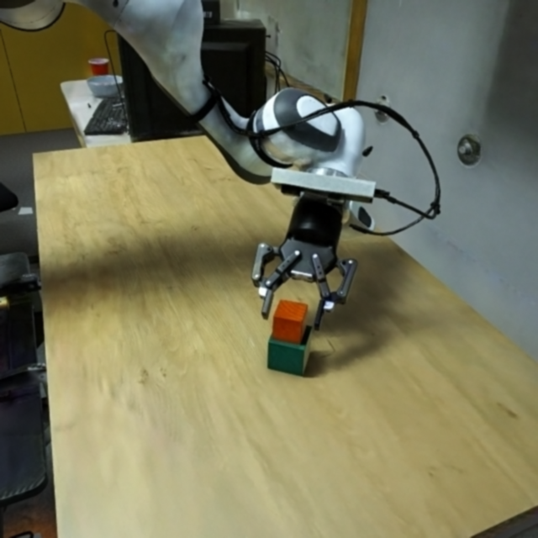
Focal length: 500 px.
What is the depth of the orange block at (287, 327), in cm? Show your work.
Real size ≈ 5.4 cm
Edges: (285, 342), (293, 301)
Size in pixels = √((293 - 285)² + (342 - 301)²) = 42 px
Depth = focal length × real size / size in pixels = 500 × 5.4 / 42 = 64.3 cm
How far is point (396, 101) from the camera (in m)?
1.435
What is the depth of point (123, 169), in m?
1.247
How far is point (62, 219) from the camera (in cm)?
102.4
